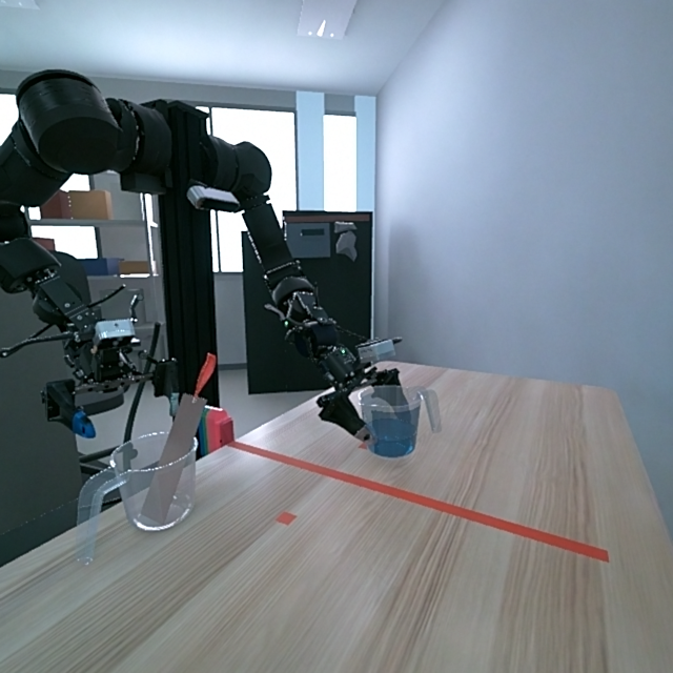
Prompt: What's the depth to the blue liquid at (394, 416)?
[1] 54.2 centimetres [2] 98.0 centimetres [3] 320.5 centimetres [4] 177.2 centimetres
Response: 1

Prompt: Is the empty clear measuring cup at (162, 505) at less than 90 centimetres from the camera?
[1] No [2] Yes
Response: 2

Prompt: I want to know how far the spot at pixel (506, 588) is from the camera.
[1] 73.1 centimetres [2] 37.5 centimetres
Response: 2

